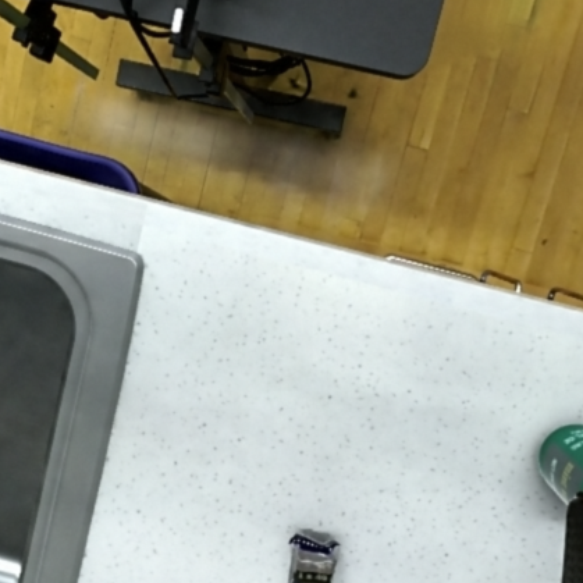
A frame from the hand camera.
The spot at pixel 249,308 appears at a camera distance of 0.335 m.
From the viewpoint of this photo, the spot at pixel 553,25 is 1.050 m away.
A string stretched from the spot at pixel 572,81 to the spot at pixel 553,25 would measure 0.155 m.
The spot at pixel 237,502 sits 0.372 m from the camera.
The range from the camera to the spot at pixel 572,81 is 1.083 m.
